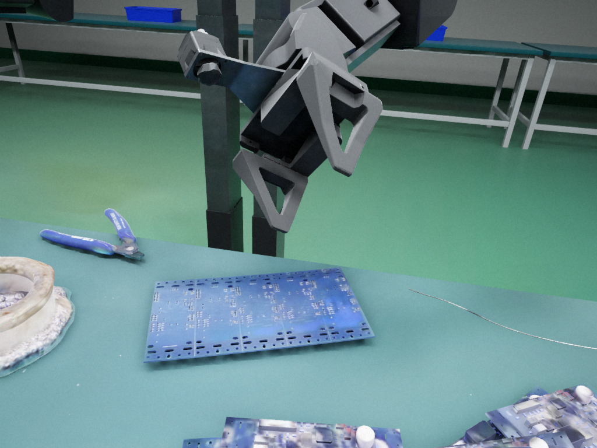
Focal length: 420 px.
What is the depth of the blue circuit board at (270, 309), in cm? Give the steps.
Real span ≈ 18.8 cm
Edge pixels: (149, 322), (357, 301)
Span in pixels = √((357 − 149)² + (322 − 301)²) = 209 px
Distance from the camera = focal length × real span / span in pixels = 420 × 18.8 / 209 = 37.8 cm
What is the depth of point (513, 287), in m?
1.683
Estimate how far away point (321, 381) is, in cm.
32.8
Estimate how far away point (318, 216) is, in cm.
213.6
